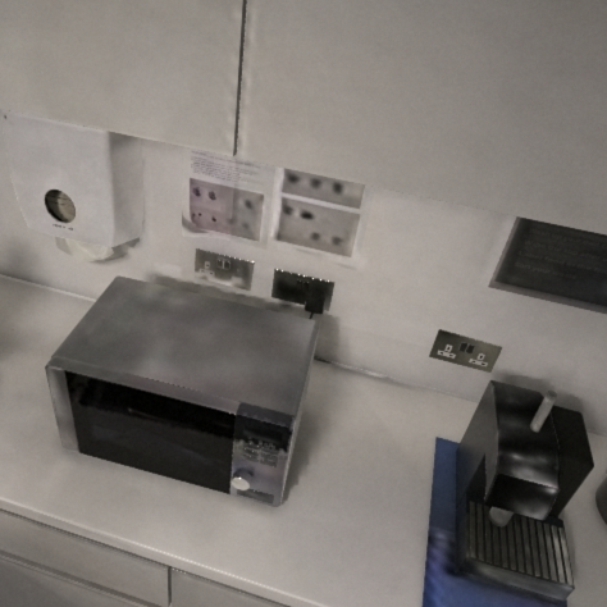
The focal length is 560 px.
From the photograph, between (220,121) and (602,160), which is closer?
(602,160)

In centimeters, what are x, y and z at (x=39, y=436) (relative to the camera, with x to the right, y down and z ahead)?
(-55.1, 27.5, 115.4)

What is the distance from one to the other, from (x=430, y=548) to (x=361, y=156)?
0.744 metres

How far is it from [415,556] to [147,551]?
1.608 ft

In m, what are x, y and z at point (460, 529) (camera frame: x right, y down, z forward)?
(0.290, 0.420, 1.090)

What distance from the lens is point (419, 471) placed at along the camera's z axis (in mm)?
1225

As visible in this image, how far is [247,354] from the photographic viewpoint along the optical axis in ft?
3.483

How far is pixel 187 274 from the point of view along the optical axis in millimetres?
1371

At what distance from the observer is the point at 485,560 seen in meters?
1.012

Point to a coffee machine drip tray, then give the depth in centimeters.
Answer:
(516, 579), 101.6 centimeters

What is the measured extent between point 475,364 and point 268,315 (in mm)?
518

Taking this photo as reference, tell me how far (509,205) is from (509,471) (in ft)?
1.453

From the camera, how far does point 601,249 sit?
1104 millimetres

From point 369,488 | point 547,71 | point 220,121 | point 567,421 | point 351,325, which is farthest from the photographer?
point 351,325

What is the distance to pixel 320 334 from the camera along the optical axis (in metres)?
1.392

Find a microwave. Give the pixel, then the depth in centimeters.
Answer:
(208,384), 98.9 centimeters

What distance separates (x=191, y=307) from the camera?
1140 millimetres

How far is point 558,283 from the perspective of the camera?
1167 millimetres

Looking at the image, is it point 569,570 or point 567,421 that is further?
point 567,421
